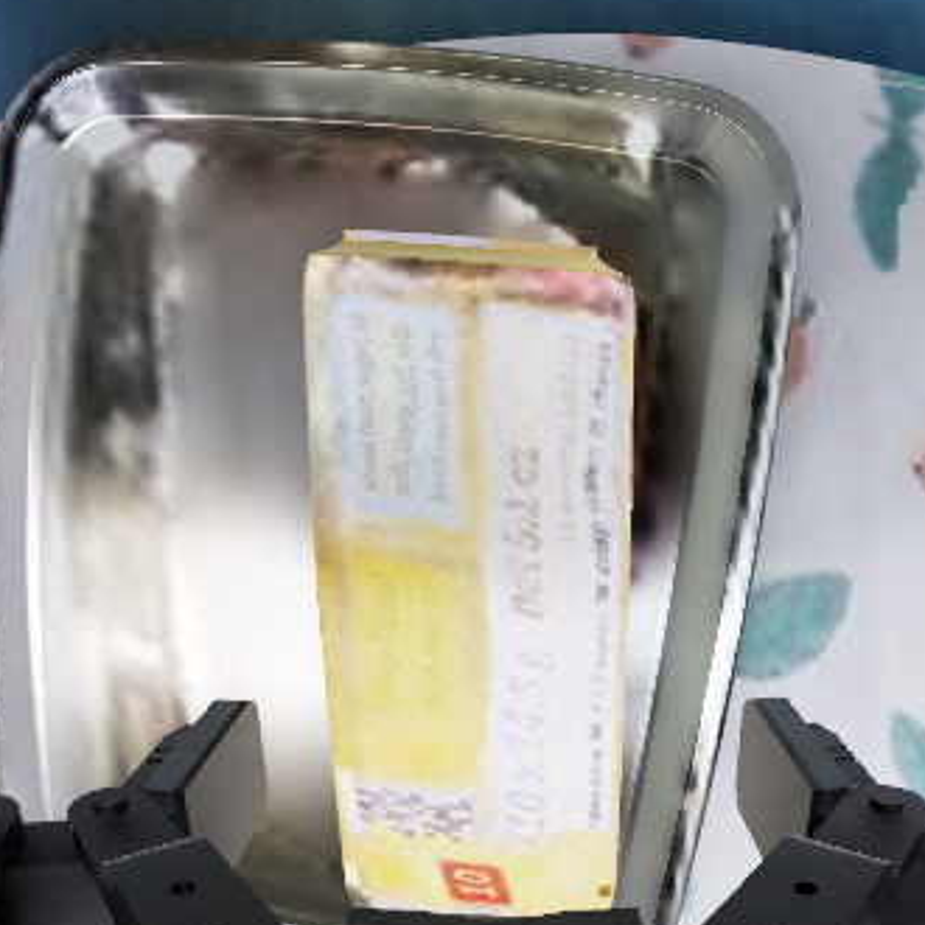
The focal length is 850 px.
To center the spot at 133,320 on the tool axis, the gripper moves 9.6 cm to the left and 8.0 cm up.
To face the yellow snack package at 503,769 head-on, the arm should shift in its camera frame down.
